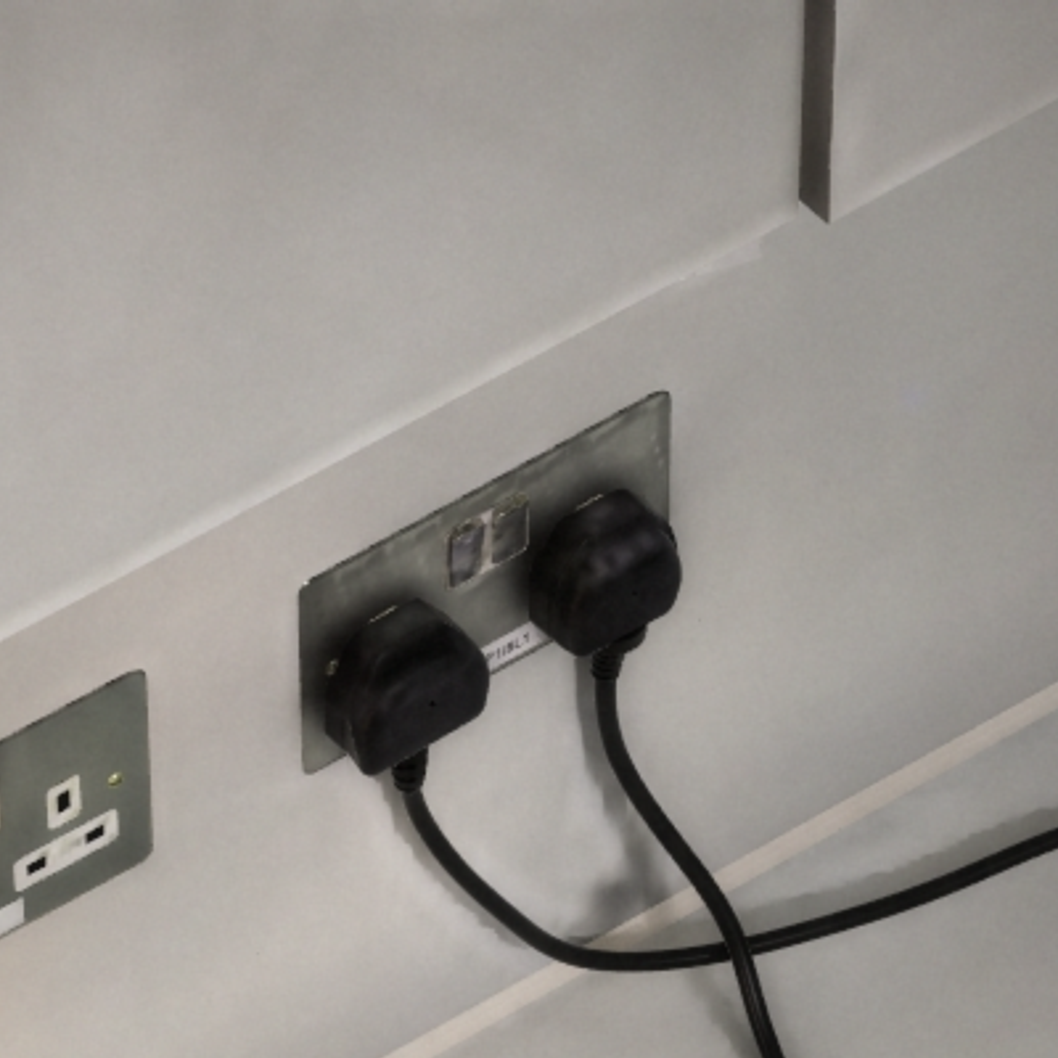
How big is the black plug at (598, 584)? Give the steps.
True size ≈ 5.2 cm
Opposite edges: (555, 639), (658, 511)
Size in pixels = √((658 − 555)² + (639 − 511)²) = 164 px
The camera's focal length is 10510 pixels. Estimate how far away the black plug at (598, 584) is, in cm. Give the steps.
Distance = focal length × true size / size in pixels = 10510 × 5.2 / 164 = 333.2 cm
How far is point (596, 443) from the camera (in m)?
3.308
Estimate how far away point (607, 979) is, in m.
3.479
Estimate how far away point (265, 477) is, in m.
2.734
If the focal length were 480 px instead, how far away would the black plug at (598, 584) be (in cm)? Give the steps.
Distance = focal length × true size / size in pixels = 480 × 5.2 / 164 = 15.2 cm
